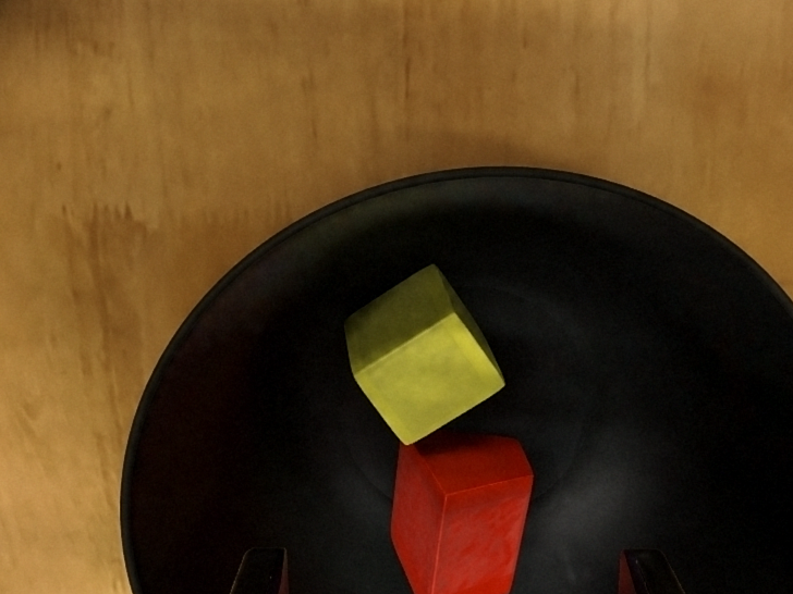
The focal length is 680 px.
Compute the lateral displacement of point 271,531 from the center of the fingertips. Answer in inches. Use a full sentence.
For the fingers to line up with point 271,531, the hand should shift 2 inches left.
How far forward must the end effector still travel before its fingertips draw even with the red block at pixel 451,493 in inches? Use a full sentence.
The fingertips would draw even with the red block at pixel 451,493 after a forward move of 2 inches.
fingers -> the yellow block at pixel 414,337: lateral, vertical, depth in inches? Use a full sentence.
Your fingertips get to the yellow block at pixel 414,337 if you move the hand 0 inches left, 1 inch up and 2 inches forward.
